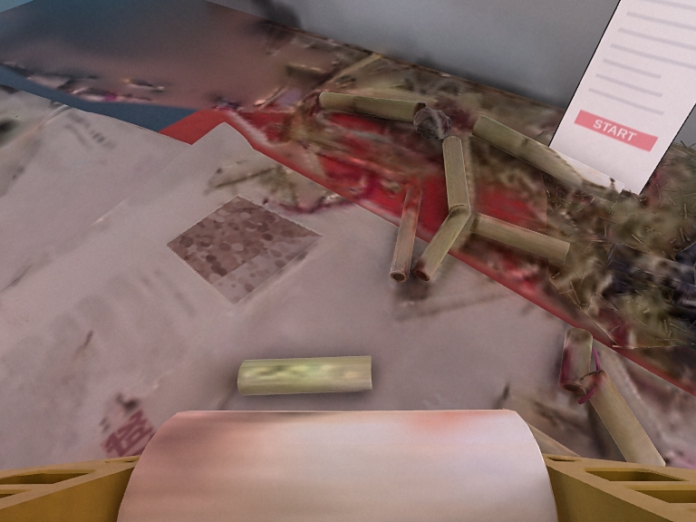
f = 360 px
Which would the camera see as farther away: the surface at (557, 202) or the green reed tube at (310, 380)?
The surface at (557, 202) is more distant.

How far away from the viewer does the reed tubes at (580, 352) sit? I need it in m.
It's roughly 0.179 m from the lens.

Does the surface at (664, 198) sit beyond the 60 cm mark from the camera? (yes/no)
no

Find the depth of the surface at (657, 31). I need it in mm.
The camera is 222 mm from the surface at (657, 31).

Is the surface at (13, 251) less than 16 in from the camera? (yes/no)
yes

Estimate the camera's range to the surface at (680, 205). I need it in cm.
The depth is 23.7 cm.

